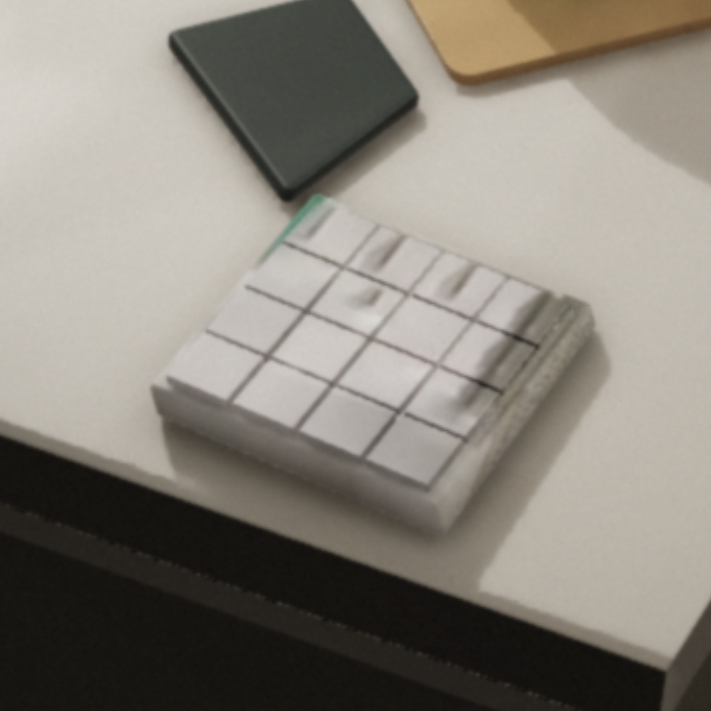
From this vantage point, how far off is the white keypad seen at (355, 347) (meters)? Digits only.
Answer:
1.40
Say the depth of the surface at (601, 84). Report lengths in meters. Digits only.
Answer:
1.52
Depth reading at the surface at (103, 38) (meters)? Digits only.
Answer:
1.52
